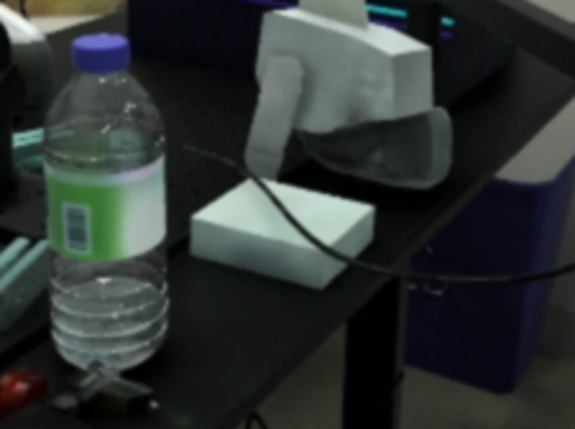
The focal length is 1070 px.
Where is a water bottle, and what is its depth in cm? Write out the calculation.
Position in the image: (93, 297)
Endpoints: (102, 74), (107, 367)
Size in pixels = sqrt((107 - 102)**2 + (367 - 74)**2) = 293 px
Real size ~ 16.8 cm
Depth = focal length * real size / size in pixels = 1070 * 16.8 / 293 = 61.4 cm
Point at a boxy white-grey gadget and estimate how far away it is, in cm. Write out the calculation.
Position in the image: (382, 121)
Endpoints: (255, 68), (431, 77)
Size in pixels = sqrt((431 - 255)**2 + (77 - 68)**2) = 176 px
Real size ~ 13.9 cm
Depth = focal length * real size / size in pixels = 1070 * 13.9 / 176 = 84.5 cm
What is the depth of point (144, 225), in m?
0.592
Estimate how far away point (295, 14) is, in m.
0.830
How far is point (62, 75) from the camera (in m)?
1.128
